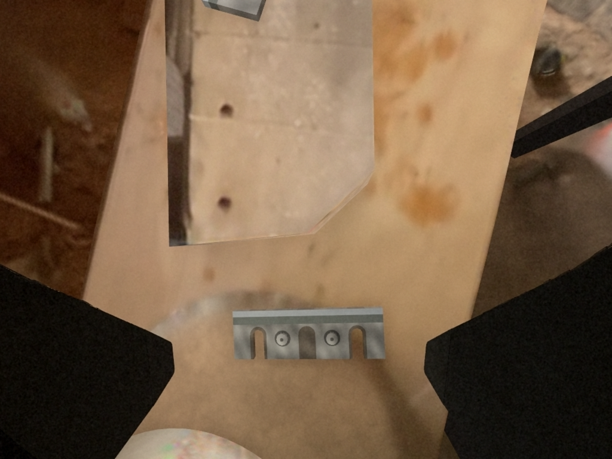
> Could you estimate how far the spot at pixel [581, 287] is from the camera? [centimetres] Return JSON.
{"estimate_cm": 4.5}
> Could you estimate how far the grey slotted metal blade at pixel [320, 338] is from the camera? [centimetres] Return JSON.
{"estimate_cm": 15.8}
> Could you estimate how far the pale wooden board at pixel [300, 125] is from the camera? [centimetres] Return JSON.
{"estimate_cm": 12.9}
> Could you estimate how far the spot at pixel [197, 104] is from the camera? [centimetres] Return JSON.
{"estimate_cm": 13.4}
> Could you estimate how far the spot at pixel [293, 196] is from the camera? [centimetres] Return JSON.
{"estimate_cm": 12.8}
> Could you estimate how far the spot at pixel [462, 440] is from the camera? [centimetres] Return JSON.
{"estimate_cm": 34.3}
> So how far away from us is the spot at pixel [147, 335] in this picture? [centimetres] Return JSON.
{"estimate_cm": 8.1}
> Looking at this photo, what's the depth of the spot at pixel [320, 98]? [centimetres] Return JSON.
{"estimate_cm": 12.8}
